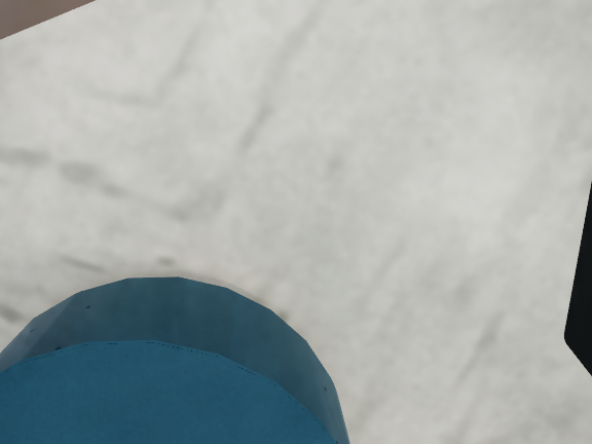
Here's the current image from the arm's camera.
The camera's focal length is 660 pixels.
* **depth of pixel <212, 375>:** 71.3 centimetres
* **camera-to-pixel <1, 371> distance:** 69.9 centimetres
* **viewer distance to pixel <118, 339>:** 70.1 centimetres
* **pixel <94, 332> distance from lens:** 72.1 centimetres
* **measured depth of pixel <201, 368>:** 71.0 centimetres
